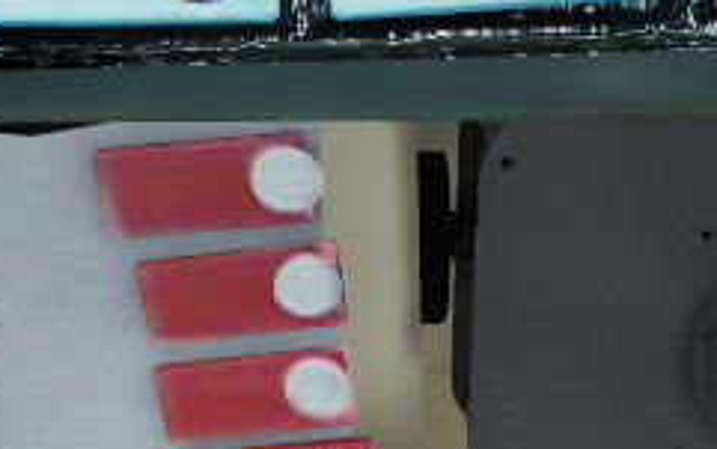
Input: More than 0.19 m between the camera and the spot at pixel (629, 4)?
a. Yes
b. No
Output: a. Yes
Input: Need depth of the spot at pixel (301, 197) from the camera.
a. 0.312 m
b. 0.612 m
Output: b. 0.612 m
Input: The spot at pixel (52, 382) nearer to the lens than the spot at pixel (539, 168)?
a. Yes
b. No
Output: a. Yes
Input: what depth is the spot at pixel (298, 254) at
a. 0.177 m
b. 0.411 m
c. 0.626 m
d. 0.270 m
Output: c. 0.626 m
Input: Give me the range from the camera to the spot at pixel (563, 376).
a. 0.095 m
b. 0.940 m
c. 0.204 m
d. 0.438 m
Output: b. 0.940 m
